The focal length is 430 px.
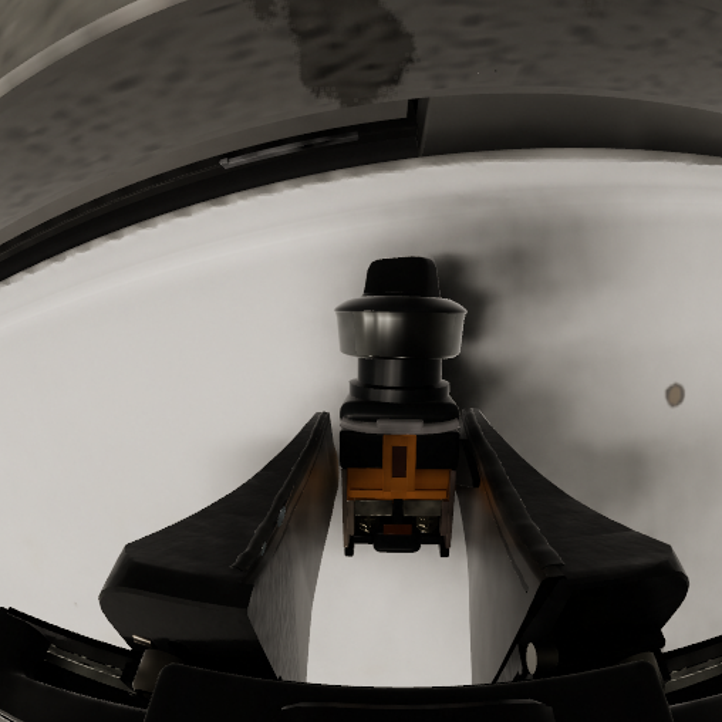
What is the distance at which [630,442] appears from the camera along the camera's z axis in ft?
0.411

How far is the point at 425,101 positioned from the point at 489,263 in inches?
2.14

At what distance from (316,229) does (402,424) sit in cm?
6.6

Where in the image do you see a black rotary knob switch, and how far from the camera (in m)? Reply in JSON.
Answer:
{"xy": [405, 479], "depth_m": 0.097}

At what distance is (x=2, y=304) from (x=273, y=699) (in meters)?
0.186

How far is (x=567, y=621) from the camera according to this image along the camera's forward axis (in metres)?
0.043

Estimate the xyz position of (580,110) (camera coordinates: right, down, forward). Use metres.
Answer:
(0.071, -0.085, 0.114)

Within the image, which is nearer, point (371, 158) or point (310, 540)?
point (310, 540)

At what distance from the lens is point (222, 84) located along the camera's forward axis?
5.1 centimetres

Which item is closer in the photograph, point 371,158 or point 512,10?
point 512,10

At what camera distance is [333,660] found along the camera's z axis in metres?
0.140

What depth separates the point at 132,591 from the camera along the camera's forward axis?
4.1cm

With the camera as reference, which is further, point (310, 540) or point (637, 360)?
point (637, 360)

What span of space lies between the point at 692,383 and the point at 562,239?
0.071 meters

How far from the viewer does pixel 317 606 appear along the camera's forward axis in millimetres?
138

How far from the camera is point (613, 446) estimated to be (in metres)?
0.126

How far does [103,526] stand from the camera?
141mm

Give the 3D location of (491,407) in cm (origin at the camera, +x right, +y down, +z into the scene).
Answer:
(4.0, 1.4, 12.7)
